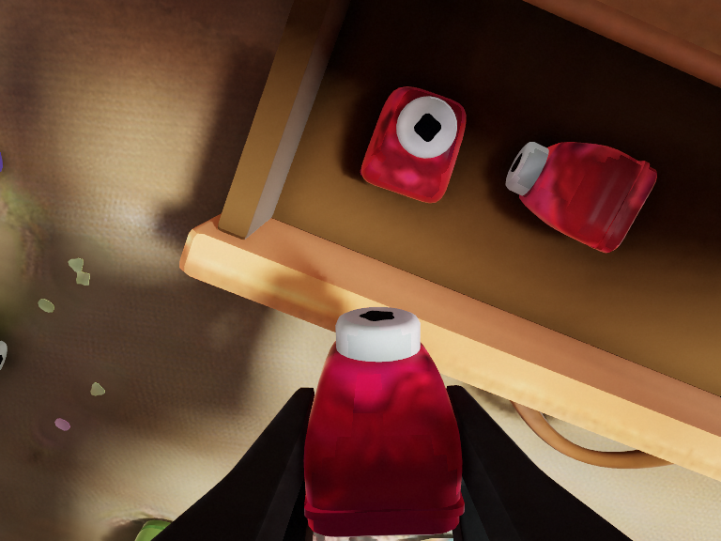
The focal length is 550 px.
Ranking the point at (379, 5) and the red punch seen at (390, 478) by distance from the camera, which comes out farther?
The more distant is the point at (379, 5).
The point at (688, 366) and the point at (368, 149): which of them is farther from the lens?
The farther one is the point at (688, 366).
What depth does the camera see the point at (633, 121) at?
Its depth is about 17.0 centimetres.
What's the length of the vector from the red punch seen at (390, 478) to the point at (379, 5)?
It's about 13.7 centimetres.
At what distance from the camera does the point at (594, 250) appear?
Looks like 18.0 centimetres.
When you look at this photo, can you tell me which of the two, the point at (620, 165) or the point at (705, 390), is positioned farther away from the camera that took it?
I'd go with the point at (705, 390).
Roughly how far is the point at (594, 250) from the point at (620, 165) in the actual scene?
They're about 4.2 centimetres apart.
